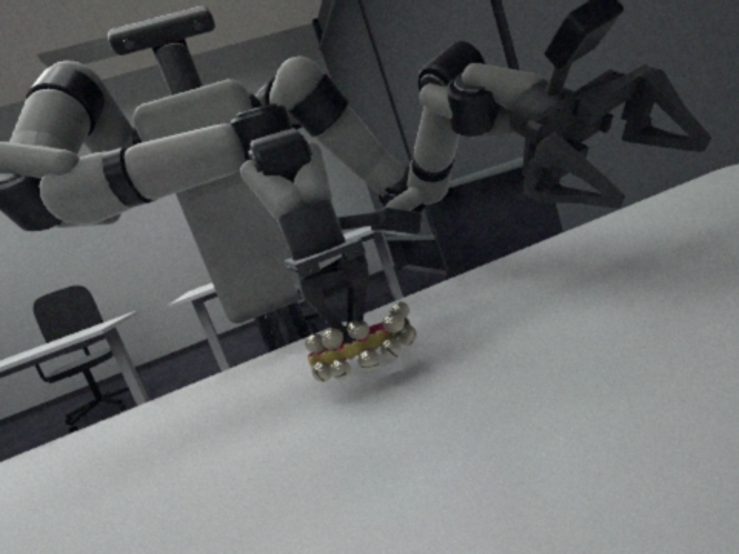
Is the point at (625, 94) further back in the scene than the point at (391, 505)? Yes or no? yes
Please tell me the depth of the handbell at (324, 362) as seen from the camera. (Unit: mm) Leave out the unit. 355
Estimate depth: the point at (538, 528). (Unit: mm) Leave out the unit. 182
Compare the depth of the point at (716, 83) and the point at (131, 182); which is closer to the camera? point at (131, 182)
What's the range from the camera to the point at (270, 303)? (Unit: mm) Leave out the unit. 743
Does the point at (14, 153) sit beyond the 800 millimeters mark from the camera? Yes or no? no
